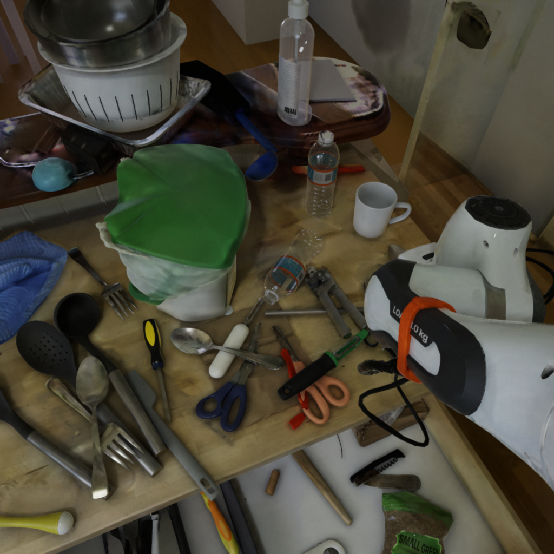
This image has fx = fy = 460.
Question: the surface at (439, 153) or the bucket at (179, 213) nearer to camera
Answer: bucket at (179, 213)

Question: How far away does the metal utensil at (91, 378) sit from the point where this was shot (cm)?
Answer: 74.7

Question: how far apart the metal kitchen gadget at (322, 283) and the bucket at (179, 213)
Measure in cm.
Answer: 32.2

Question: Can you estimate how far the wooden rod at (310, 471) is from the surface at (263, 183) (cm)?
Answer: 63.8

